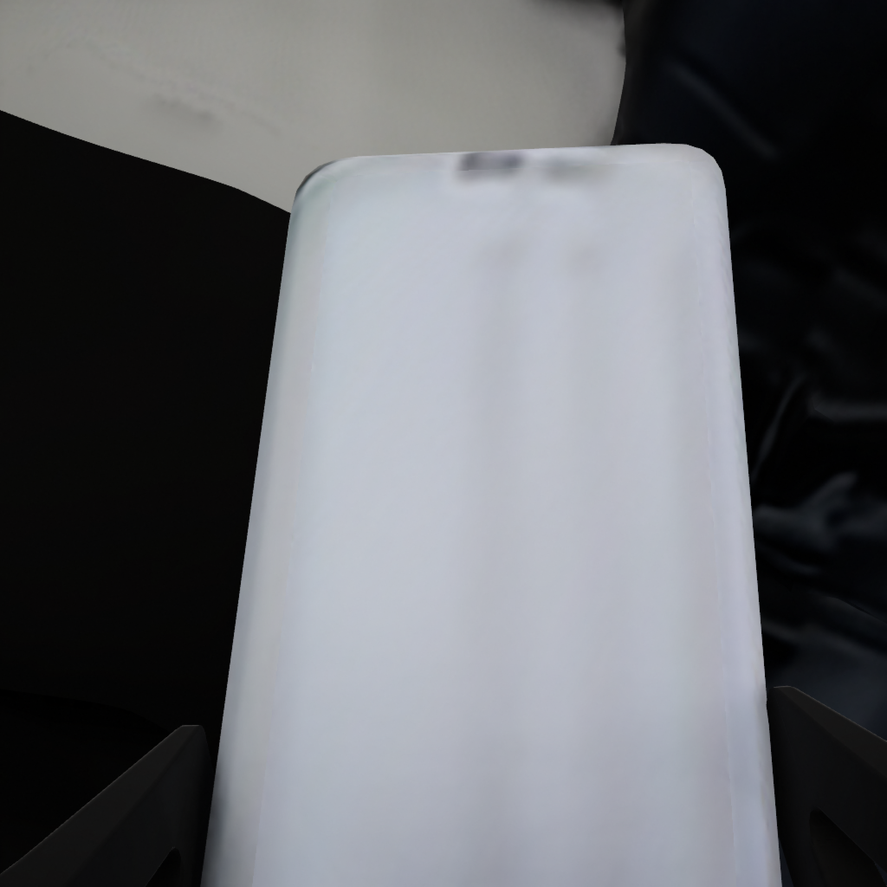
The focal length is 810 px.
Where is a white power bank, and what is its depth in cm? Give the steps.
Pixel: (484, 493)
Endpoints: (250, 514), (751, 514)
Size in the image = 751 - 250 = 501 px
Real size ~ 6.9 cm
Depth = focal length * real size / size in the image = 810 * 6.9 / 501 = 11.2 cm
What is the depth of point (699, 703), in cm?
10.2
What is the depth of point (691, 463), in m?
0.113
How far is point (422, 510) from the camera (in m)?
0.110
